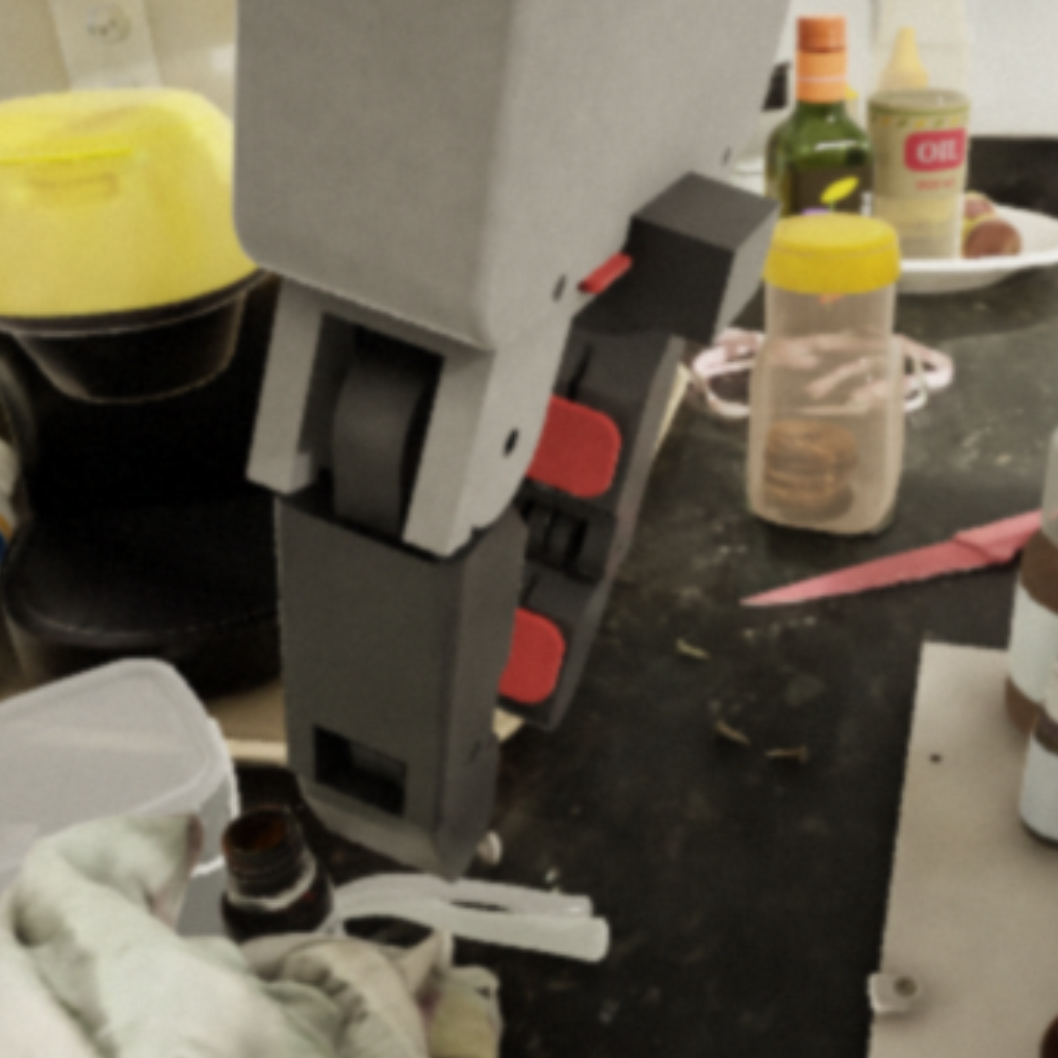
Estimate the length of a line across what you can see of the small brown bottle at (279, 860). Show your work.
True span: about 3.6 cm
Endpoints: (276, 805), (284, 935)
Span in the image = sqrt((284 - 276)^2 + (935 - 805)^2) = 130 px
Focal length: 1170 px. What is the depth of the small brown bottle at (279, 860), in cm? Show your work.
Distance from the camera = focal length * true span / span in the image = 1170 * 3.6 / 130 = 32.4 cm
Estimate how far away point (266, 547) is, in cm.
53.4
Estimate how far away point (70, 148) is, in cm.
39.4
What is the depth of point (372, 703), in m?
0.253
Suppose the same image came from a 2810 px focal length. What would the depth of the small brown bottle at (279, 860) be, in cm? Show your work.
Distance from the camera = focal length * true span / span in the image = 2810 * 3.6 / 130 = 77.8 cm
